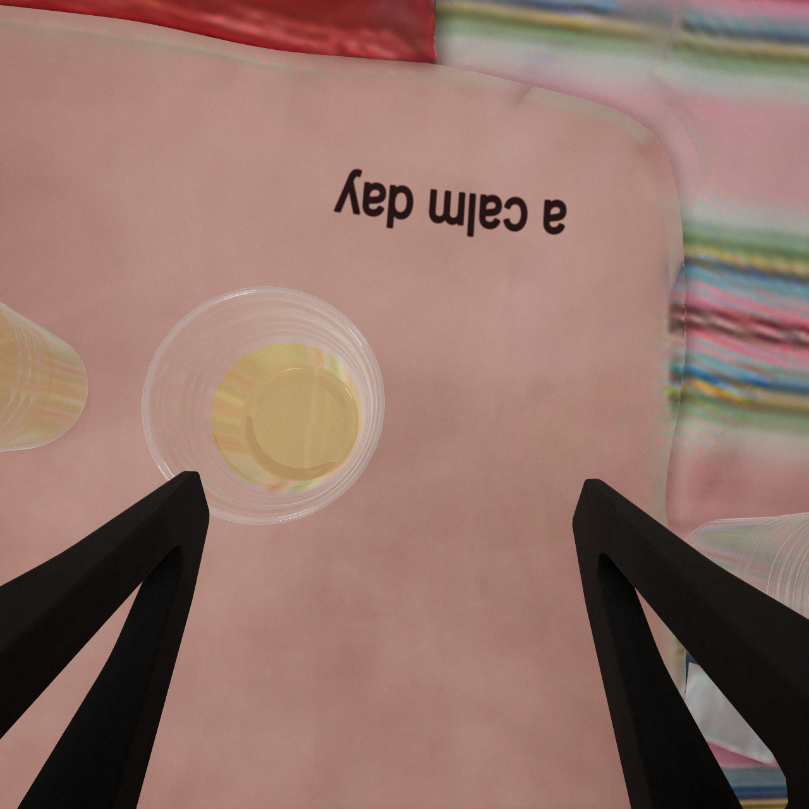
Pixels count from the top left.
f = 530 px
How far do the arm's fingertips sit from the spot at pixel (644, 503)? (Unit: cm) A rough figure will do. Format: JSON
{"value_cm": 16}

how far left-right is the spot at pixel (177, 158) relative to the hand
(Unit: cm) A rough figure will do. Format: JSON Use signs: + is right.
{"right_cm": -10}

Please say distance from gripper finger tip until the spot at pixel (670, 342). (Unit: cm) A rough figure will do. Format: JSON
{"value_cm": 18}

How much farther forward along the tool axis is the spot at pixel (177, 158) than the fingertips? (Unit: cm) A rough figure will do. Format: JSON
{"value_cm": 17}

